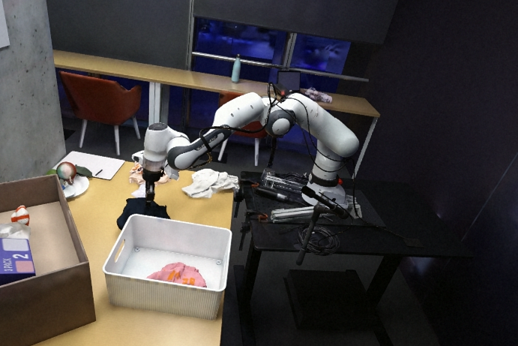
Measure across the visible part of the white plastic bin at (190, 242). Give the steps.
Actual size ≈ 39.6 cm
Edge pixels: (108, 256), (227, 275)
Size in pixels = √((227 - 108)² + (275 - 256)²) = 121 px
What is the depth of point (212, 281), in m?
1.271
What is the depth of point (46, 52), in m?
1.532
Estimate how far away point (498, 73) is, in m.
1.867
